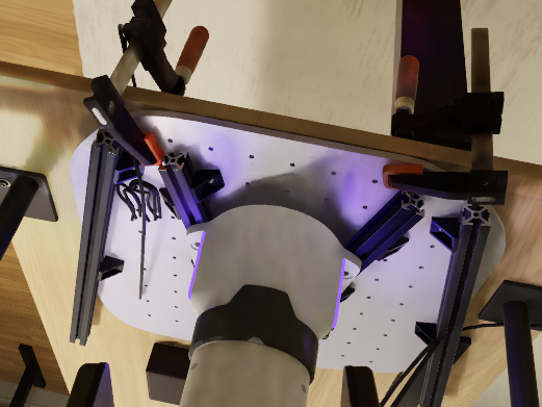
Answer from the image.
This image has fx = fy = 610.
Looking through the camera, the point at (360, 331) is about 806 millimeters away.
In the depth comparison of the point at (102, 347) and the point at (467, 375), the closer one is the point at (467, 375).
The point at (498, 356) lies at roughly 818 millimeters from the camera.
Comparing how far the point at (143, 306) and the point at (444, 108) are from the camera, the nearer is the point at (444, 108).
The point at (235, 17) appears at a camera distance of 1536 millimeters.
